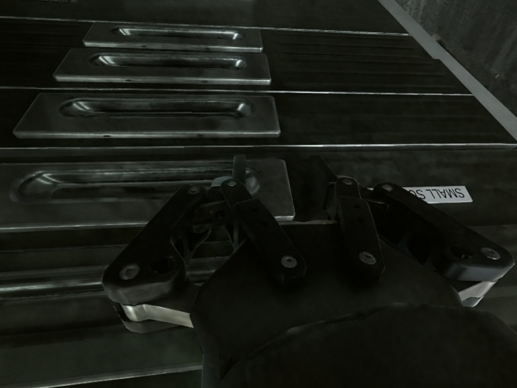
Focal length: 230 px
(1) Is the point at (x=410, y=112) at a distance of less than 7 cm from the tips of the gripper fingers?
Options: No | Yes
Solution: No
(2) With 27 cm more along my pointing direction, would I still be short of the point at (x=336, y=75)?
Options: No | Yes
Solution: No
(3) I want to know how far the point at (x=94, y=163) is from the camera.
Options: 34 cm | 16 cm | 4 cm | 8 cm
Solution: 16 cm
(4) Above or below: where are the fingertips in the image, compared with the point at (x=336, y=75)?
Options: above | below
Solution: below
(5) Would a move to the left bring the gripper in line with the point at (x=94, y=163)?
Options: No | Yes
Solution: Yes
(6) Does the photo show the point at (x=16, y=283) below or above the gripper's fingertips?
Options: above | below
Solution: below
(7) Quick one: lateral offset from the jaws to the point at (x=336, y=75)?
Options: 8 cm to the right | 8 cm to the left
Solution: 8 cm to the right
